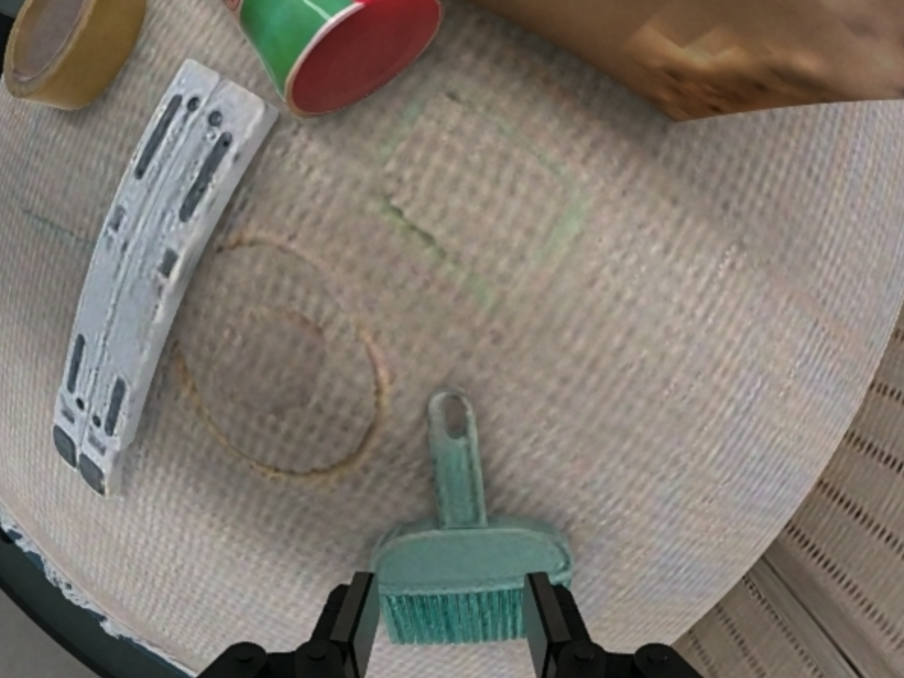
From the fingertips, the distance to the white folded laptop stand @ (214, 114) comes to 22.1 centimetres.
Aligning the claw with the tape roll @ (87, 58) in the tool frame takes 19.8 centimetres left and 23.2 centimetres up.
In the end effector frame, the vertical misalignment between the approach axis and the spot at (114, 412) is 3.5 centimetres up.
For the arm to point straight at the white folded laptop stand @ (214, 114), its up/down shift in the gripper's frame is 18.6 centimetres up.
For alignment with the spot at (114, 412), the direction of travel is left.
